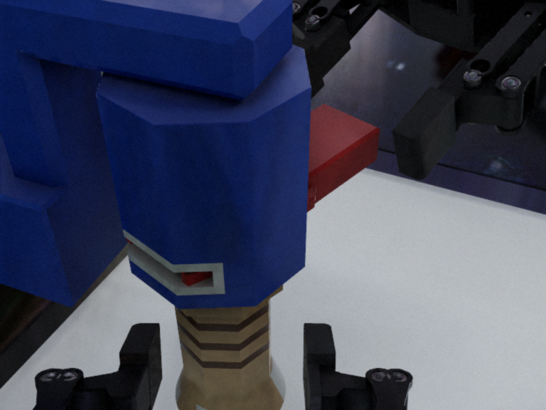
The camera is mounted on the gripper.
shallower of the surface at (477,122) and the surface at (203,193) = The surface at (203,193)
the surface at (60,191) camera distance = 16 cm
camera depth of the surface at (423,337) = 40 cm
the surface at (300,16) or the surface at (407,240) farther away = The surface at (407,240)
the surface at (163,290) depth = 16 cm
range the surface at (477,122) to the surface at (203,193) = 9 cm
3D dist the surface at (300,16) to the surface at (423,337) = 25 cm
